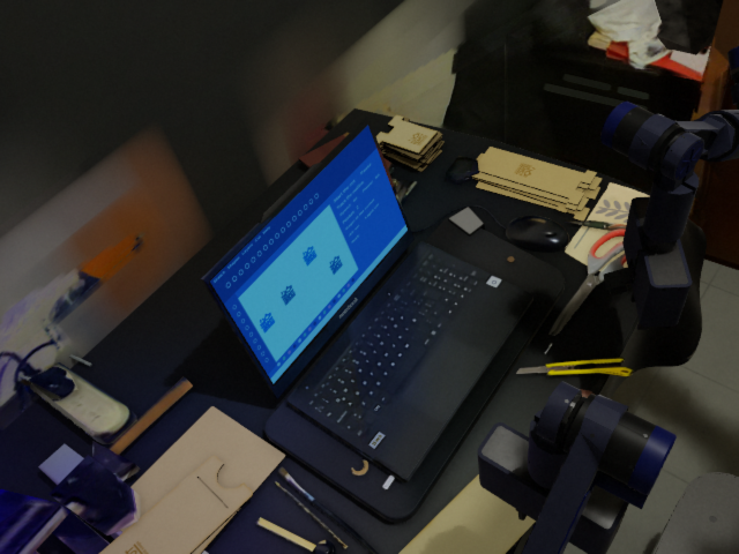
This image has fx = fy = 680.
(1) Tell me the distance between the camera and the black laptop stand at (284, 424). In centimeters, please.
Solution: 102.7
(2) Work out how far the point at (494, 395) is from the black laptop stand at (284, 424). In centimeters, please.
Solution: 32.1
(3) Estimate the distance between the camera and the black mouse at (545, 230). In centimeters, please.
Solution: 116.3
